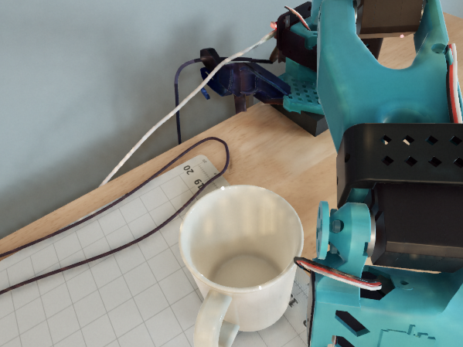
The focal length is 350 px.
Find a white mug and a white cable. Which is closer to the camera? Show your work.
White mug: pixel (229, 251), depth: about 30.6 cm
White cable: pixel (170, 113), depth: about 38.0 cm
Compare the depths: 30.6 < 38.0
Closer: white mug
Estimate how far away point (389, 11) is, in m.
0.19
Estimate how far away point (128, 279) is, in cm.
32.2
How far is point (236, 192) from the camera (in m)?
0.25
